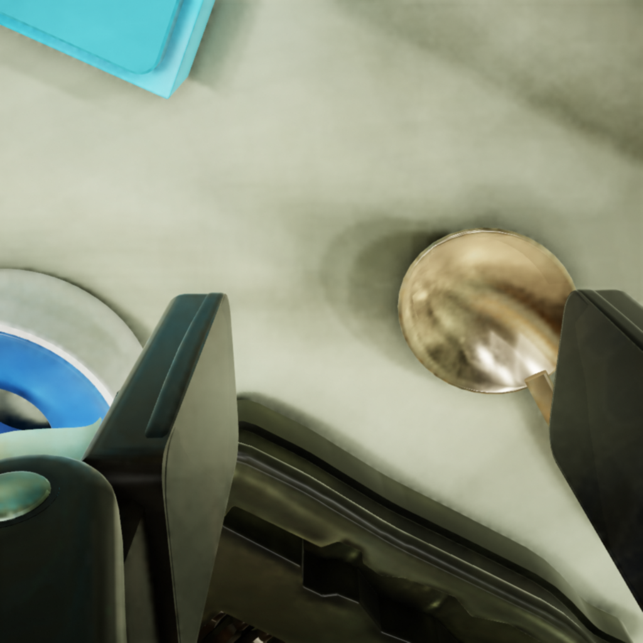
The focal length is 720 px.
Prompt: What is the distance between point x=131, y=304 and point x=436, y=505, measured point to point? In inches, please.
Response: Approximately 3.3 inches

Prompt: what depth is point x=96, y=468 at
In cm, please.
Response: Approximately 5.0 centimeters

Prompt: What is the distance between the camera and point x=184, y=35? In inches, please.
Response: Approximately 4.2 inches

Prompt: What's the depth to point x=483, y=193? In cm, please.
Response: Approximately 14.0 centimeters

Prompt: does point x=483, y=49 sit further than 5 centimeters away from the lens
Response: Yes

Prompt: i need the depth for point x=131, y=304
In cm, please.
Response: Approximately 15.0 centimeters

